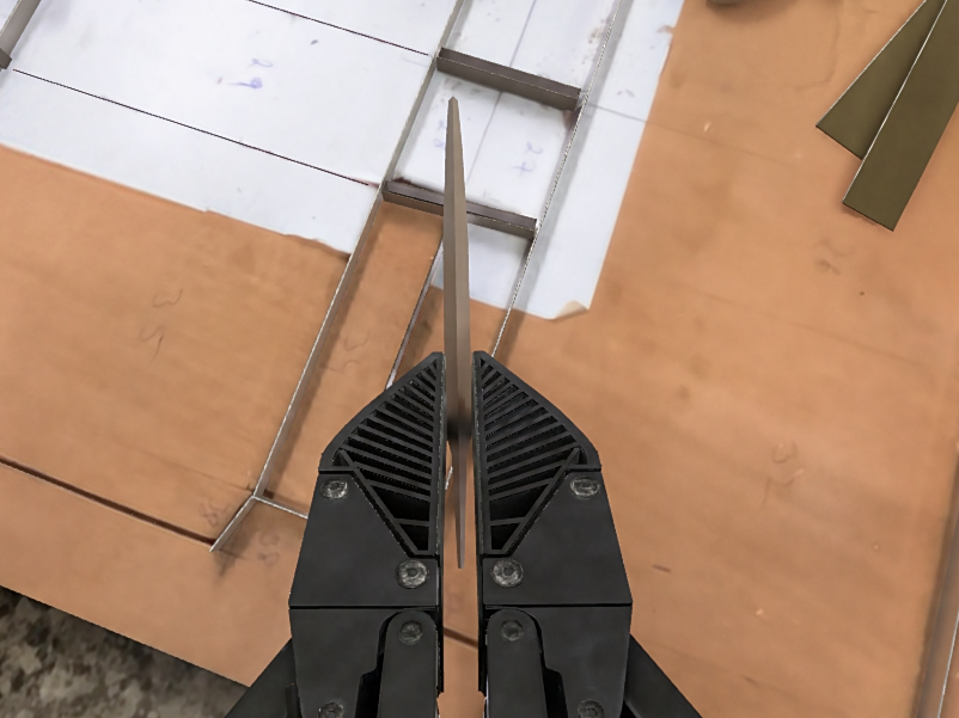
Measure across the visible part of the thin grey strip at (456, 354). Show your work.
Physical size ≈ 13.4 cm
Edges: (453, 97), (460, 568)
Apparent size = sqrt((460 - 453)^2 + (568 - 97)^2) = 471 px
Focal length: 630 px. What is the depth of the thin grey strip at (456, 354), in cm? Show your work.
Distance = focal length * physical size / apparent size = 630 * 13.4 / 471 = 17.9 cm
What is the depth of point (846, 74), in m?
0.274
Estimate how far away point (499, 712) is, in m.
0.087
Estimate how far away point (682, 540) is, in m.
0.234
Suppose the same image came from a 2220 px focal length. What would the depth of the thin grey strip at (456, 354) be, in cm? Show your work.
Distance = focal length * physical size / apparent size = 2220 * 13.4 / 471 = 63.2 cm
